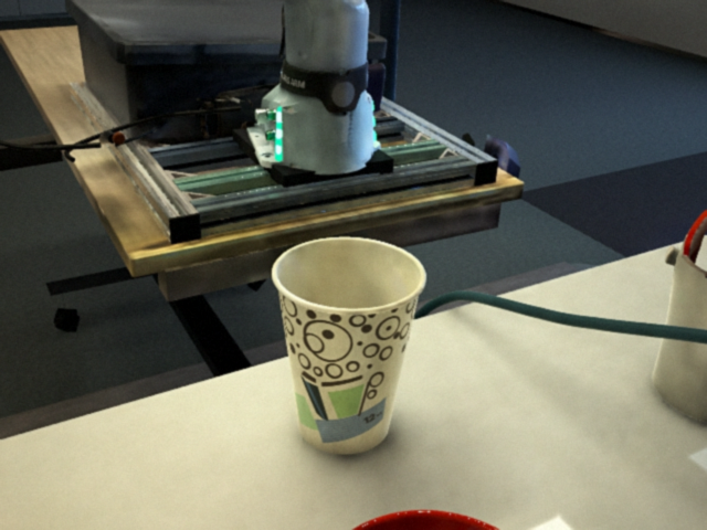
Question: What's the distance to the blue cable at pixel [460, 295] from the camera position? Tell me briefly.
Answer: 62 centimetres from the camera.

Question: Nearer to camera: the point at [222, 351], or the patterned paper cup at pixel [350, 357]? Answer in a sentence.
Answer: The closer one is the patterned paper cup at pixel [350, 357].

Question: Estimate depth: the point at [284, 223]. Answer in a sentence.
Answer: The depth is 104 centimetres.

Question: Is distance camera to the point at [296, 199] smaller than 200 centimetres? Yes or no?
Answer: Yes.

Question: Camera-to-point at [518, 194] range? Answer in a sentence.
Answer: It's about 121 centimetres away.

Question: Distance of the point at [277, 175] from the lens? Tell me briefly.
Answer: About 107 centimetres from the camera.

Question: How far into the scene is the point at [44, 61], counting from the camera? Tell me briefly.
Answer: Roughly 165 centimetres from the viewpoint.

